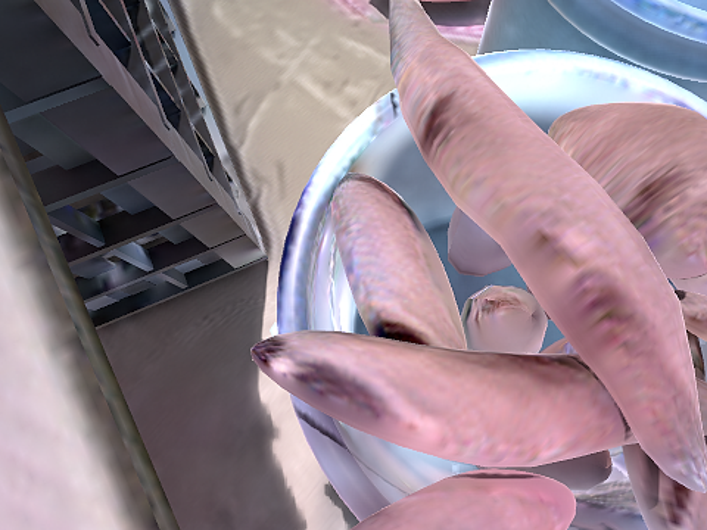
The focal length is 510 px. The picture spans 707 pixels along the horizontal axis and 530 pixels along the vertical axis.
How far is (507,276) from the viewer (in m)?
0.367

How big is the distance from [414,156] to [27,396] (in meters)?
0.200

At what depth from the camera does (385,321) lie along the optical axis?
16.4 cm

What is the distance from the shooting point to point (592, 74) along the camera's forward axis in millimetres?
202

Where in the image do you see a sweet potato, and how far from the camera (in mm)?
(491, 427), 136 mm

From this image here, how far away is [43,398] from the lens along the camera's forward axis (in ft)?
0.265

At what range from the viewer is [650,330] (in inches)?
5.00

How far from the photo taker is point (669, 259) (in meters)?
0.134

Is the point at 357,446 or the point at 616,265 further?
the point at 357,446

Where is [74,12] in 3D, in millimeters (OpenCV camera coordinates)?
(-85, -78, 163)

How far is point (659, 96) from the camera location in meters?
0.198

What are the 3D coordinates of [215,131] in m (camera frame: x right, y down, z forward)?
(-0.106, -0.104, 0.405)

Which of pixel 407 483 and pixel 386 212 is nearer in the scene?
pixel 386 212

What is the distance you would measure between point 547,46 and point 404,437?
243 millimetres

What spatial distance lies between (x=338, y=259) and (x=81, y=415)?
0.565 ft

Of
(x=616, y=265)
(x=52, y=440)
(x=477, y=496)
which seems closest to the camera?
(x=52, y=440)

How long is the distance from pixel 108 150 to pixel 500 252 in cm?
18.7

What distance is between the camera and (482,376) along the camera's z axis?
0.142m
